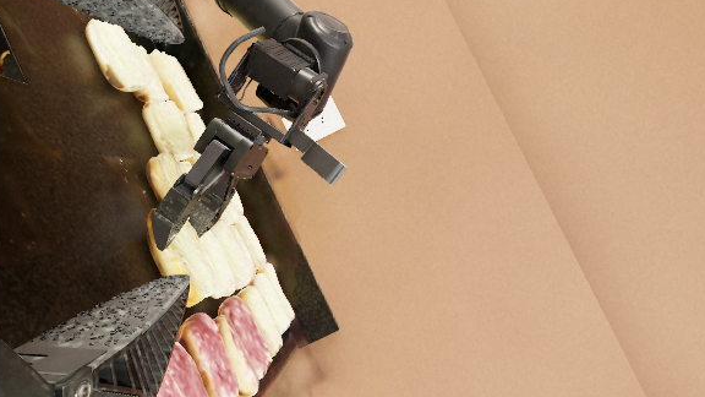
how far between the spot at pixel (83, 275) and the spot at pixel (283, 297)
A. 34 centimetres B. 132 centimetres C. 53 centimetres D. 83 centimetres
C
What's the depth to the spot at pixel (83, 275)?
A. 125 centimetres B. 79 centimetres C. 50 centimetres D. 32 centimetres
C
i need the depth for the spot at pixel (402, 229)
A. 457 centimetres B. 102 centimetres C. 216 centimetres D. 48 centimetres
B
